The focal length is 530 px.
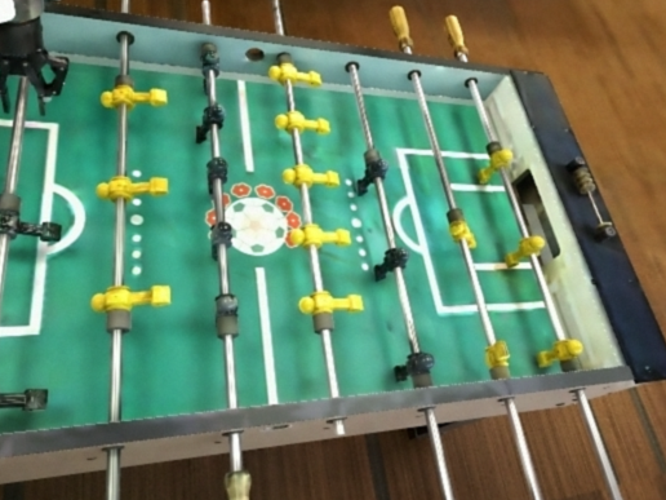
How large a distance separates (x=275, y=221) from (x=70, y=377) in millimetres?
414

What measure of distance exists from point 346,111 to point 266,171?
10.14 inches

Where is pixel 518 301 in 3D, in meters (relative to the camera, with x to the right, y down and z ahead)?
(0.375, 0.103, 1.079)

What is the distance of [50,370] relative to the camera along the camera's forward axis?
2.506 feet

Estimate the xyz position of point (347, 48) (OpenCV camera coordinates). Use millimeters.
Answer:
(32, -420, 1090)

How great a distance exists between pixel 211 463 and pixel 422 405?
2.897 feet

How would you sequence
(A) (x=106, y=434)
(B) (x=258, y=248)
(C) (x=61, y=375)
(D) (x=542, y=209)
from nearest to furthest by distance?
1. (A) (x=106, y=434)
2. (C) (x=61, y=375)
3. (B) (x=258, y=248)
4. (D) (x=542, y=209)

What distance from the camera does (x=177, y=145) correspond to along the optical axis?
98.8cm

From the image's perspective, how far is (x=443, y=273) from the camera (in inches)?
41.38

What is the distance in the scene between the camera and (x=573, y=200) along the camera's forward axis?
43.14 inches

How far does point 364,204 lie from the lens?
1064 millimetres

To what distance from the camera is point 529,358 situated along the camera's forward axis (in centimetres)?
102.7

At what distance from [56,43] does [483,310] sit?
0.903m

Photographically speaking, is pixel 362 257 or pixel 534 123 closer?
pixel 362 257

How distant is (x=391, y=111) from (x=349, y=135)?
0.141 metres

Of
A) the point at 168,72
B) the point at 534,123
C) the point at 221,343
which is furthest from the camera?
the point at 534,123

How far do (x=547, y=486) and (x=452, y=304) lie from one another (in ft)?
3.538

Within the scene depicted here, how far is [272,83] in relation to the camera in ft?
3.694

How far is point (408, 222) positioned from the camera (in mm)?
1079

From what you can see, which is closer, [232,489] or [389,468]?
[232,489]

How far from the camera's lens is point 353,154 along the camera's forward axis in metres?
1.112

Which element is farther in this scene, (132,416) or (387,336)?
(387,336)

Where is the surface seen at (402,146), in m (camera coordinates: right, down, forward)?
(0.153, -0.229, 1.167)
